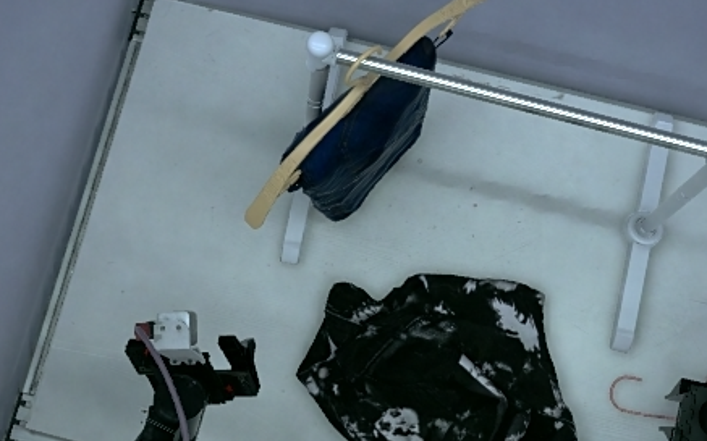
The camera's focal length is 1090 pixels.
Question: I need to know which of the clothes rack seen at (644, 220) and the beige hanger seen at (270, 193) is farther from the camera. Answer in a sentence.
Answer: Of the clothes rack seen at (644, 220) and the beige hanger seen at (270, 193), the more remote from the camera is the clothes rack.

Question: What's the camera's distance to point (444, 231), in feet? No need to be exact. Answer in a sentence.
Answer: The range from the camera to point (444, 231) is 6 ft.

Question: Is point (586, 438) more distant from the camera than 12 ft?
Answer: no

